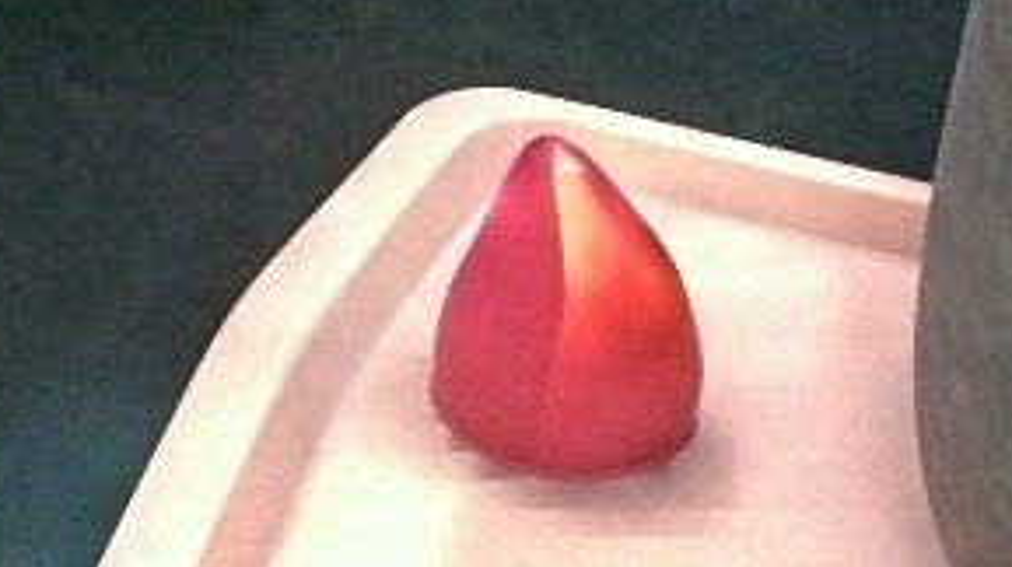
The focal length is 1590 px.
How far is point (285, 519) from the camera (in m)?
0.225
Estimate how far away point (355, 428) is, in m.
0.240
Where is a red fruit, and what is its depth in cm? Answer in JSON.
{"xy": [572, 323], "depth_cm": 21.9}
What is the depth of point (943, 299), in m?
0.180
